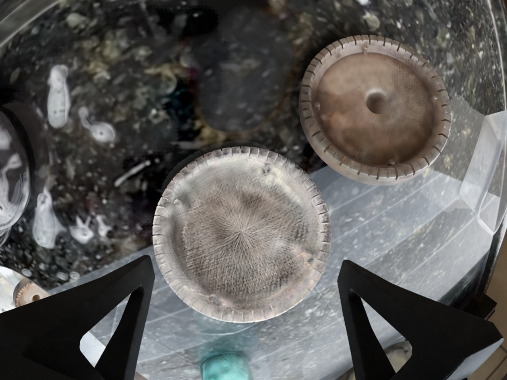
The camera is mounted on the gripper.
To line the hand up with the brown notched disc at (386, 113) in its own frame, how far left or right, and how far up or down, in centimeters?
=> right: 6.9 centimeters; up: 6.9 centimeters
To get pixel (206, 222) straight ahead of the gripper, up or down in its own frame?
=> up
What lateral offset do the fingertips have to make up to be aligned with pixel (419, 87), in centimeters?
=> right: 9.1 centimeters
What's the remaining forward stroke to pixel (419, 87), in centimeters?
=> 3.1 centimeters
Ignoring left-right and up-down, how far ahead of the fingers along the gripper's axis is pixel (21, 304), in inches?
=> 1.8 inches
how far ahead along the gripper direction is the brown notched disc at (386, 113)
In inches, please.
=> 1.1 inches
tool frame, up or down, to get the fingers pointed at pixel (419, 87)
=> up
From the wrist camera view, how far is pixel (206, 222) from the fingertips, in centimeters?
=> 2.9 centimeters
